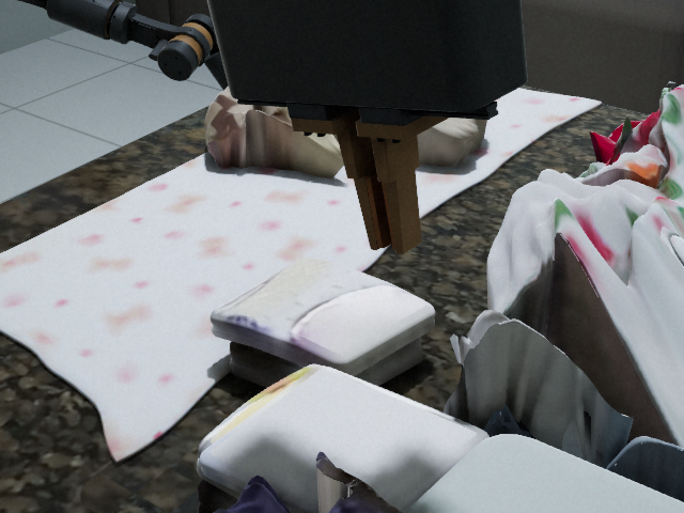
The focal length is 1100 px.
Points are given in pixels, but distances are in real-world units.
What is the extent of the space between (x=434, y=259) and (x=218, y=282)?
166 millimetres

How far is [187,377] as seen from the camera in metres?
0.710

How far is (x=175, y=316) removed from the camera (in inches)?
30.37

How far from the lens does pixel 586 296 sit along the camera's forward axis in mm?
645

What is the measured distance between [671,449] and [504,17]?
22.4 cm

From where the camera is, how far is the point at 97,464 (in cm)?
64.4

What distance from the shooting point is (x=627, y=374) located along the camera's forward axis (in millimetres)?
631

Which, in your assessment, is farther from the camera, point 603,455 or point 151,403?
point 151,403

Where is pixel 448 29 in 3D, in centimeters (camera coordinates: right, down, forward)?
(3.9, -8.2, 39.9)

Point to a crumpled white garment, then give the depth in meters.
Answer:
(673, 237), 0.665 meters

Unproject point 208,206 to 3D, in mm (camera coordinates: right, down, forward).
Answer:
(-111, -41, 914)

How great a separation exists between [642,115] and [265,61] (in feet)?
2.272

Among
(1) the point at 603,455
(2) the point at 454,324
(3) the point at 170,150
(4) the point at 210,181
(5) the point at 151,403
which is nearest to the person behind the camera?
(1) the point at 603,455

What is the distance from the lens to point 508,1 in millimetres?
413

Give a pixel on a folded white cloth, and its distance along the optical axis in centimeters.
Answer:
(325, 328), 67.8 centimeters

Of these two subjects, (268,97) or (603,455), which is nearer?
(268,97)

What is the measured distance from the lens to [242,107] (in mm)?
978

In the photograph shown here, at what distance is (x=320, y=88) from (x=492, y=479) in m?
0.188

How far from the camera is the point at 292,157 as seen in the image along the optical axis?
96.3 cm
